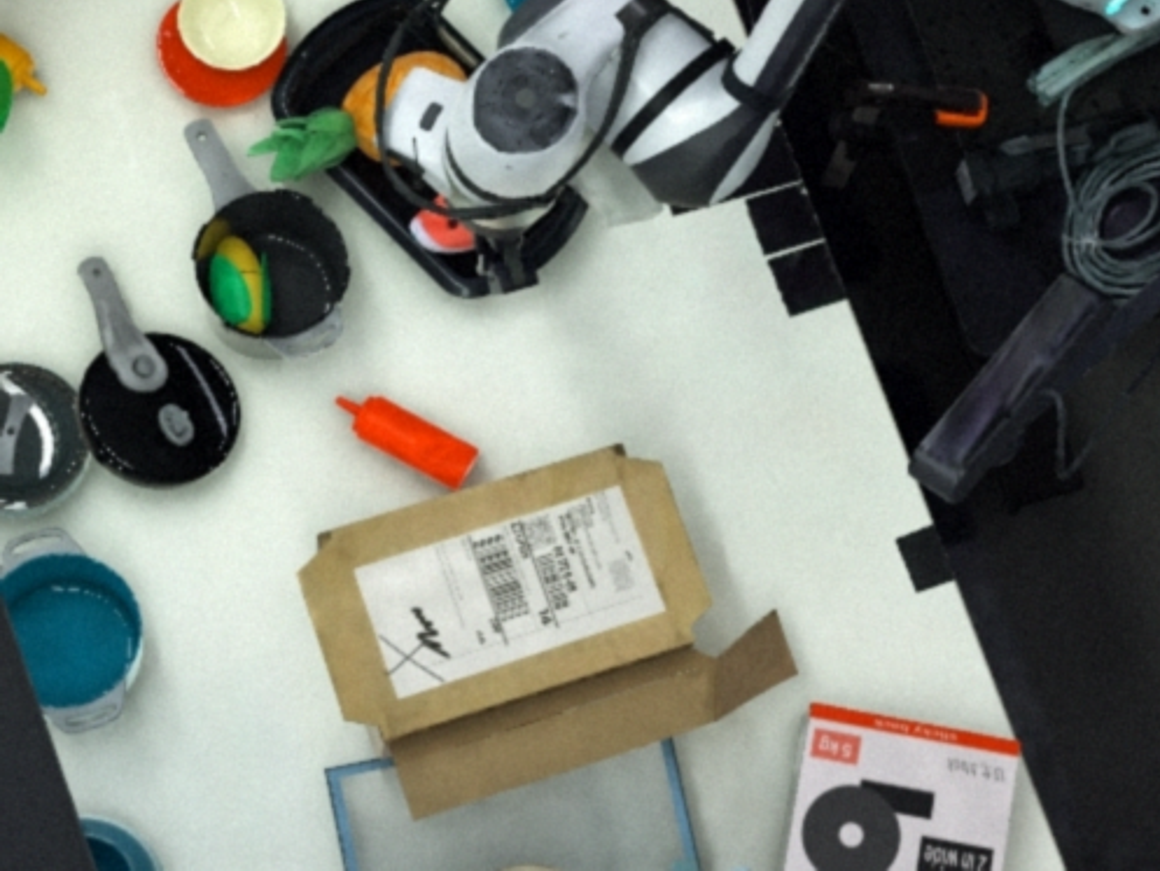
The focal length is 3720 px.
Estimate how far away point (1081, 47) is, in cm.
293.1
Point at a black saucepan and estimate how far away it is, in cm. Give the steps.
Location: (295, 220)
Endpoints: (194, 242), (340, 234)
Span in pixels = √((340 - 194)² + (242 - 234)²) = 146 px
Actual span ≈ 10.9 cm
Distance = focal length × actual span / span in pixels = 3720 × 10.9 / 146 = 277.7 cm
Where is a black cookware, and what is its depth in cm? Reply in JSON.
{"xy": [148, 423], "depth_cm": 275.6}
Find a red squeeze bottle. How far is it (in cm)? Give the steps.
Location: (421, 442)
Endpoints: (336, 398), (468, 471)
Span in pixels = √((468 - 336)² + (471 - 398)²) = 151 px
Actual span ≈ 11.6 cm
Distance = focal length × actual span / span in pixels = 3720 × 11.6 / 151 = 285.8 cm
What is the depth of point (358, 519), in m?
2.794
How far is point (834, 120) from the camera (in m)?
2.974
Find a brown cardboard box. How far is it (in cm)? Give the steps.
Location: (484, 647)
Endpoints: (333, 687), (699, 569)
Span in pixels = √((699 - 333)² + (687 - 569)²) = 385 px
Actual span ≈ 27.6 cm
Distance = focal length × actual span / span in pixels = 3720 × 27.6 / 385 = 266.7 cm
